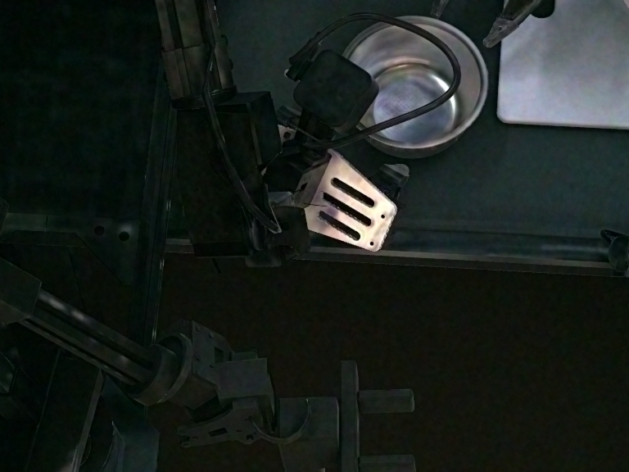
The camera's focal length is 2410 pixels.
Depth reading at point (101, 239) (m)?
1.92 meters.
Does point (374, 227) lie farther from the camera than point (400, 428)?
No.
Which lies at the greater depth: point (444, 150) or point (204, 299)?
Point (204, 299).
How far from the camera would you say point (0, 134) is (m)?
1.97 meters.
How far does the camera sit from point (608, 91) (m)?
1.96 meters.
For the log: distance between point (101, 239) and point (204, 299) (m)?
0.82 meters.
